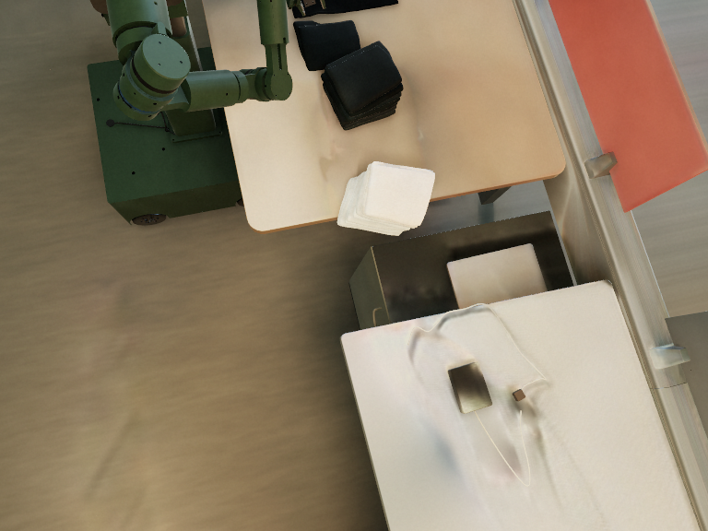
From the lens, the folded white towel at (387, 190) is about 4.5 ft away.
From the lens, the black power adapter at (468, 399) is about 4.4 ft away.
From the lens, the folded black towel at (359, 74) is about 4.7 ft away.
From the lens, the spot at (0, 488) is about 6.1 ft away.
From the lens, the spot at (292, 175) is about 4.8 ft away.
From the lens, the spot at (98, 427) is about 6.3 ft away.
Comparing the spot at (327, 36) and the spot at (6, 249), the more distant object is the spot at (6, 249).
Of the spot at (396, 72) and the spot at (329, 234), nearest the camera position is the spot at (396, 72).
